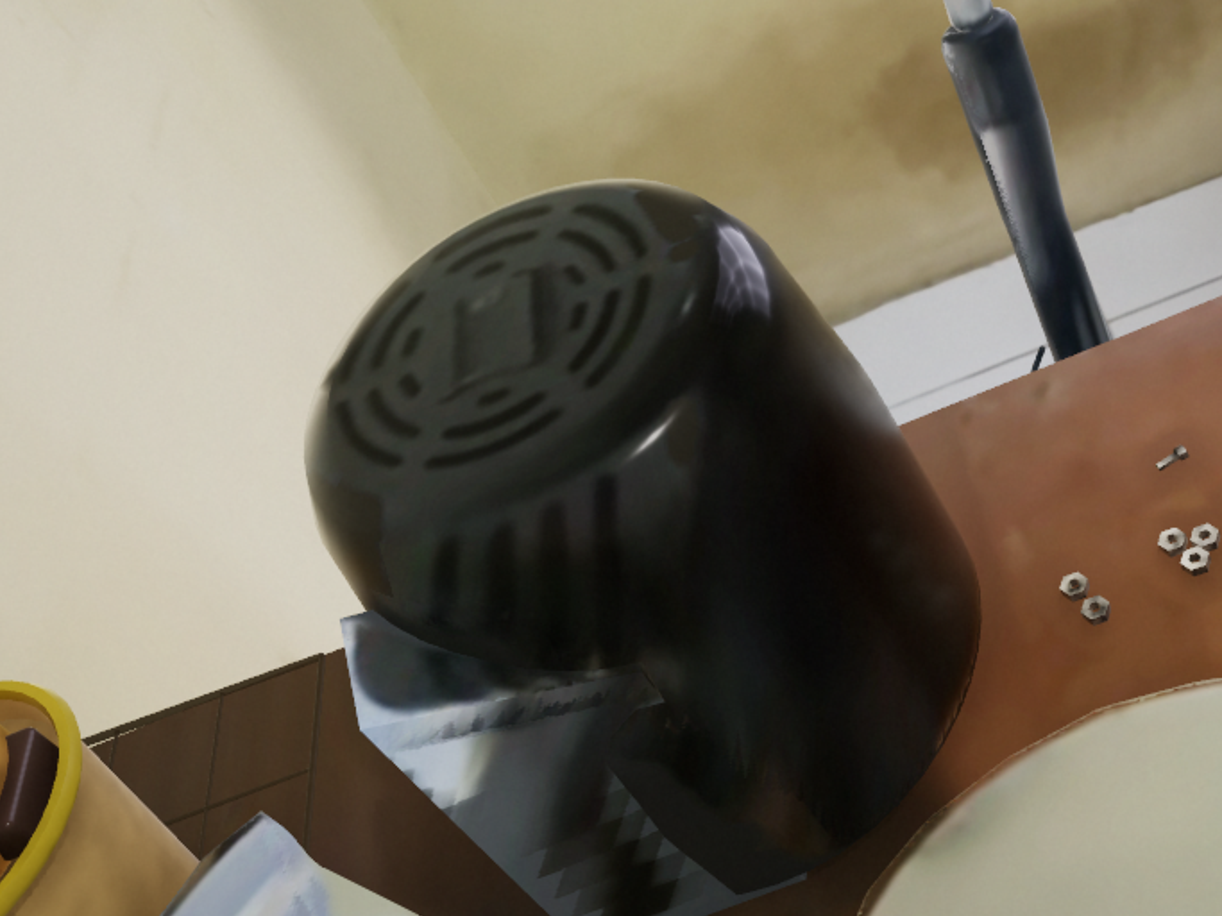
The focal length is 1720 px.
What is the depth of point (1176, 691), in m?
0.409
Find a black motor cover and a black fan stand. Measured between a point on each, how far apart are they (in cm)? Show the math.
Black motor cover: at (655, 541), depth ≈ 36.2 cm
Black fan stand: at (1001, 86), depth ≈ 88.9 cm
Difference in the image plane ≈ 23.7 cm
Depth difference = 88.9 - 36.2 = 52.7 cm
Distance = sqrt(difference in the image plane^2 + depth difference^2) = sqrt(23.7^2 + 52.7^2) = 57.8 cm
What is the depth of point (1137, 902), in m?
0.376
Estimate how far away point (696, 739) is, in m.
0.388
